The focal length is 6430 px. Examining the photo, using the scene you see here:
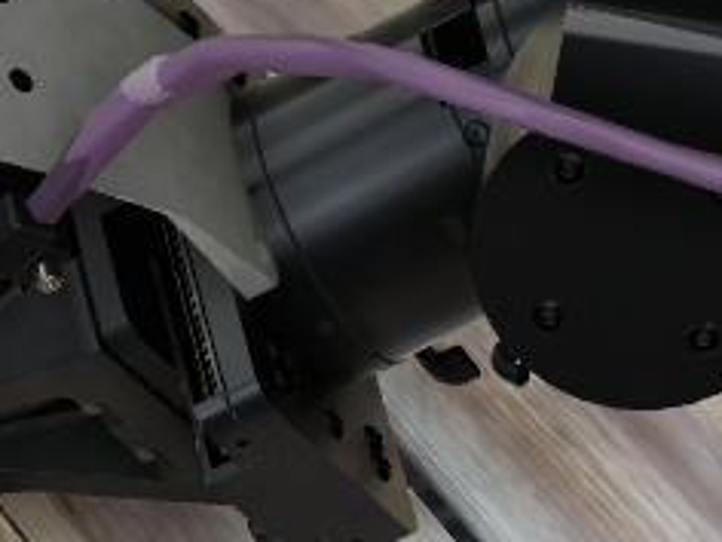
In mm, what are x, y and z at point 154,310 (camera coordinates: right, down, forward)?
(-37, 7, 1162)

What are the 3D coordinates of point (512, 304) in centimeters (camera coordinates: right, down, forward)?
(2.5, 0.6, 107.3)

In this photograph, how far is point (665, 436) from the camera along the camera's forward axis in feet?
4.09

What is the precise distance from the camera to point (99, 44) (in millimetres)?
1138

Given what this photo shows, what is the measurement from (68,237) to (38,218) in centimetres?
6.8

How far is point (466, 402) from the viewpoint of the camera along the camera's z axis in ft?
4.10

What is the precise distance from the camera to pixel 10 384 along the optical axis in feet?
3.81

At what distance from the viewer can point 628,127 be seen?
1059 mm

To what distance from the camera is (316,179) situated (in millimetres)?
1147

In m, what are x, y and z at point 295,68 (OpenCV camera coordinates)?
(-0.011, -0.033, 1.051)

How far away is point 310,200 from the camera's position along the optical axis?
3.765 ft

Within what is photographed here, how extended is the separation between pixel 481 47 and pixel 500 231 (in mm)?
92

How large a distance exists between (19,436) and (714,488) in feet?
0.45

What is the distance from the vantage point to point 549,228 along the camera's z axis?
1.07m

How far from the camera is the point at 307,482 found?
3.772 feet
